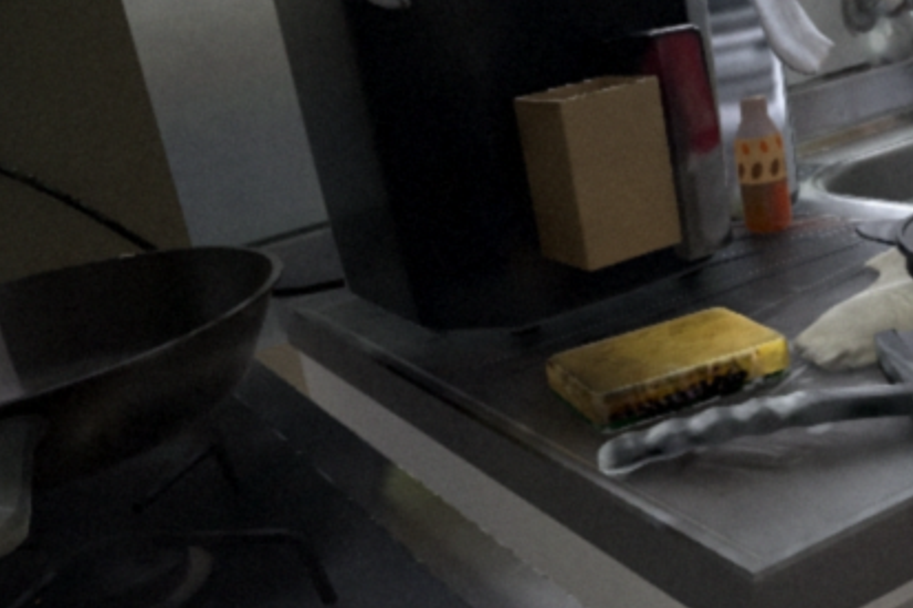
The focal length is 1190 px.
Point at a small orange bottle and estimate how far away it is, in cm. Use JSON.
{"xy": [765, 149], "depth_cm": 78.5}
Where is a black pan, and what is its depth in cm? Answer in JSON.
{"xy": [51, 350], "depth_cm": 72.1}
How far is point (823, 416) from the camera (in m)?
0.478
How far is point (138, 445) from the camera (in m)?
0.537
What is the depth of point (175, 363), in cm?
52.7
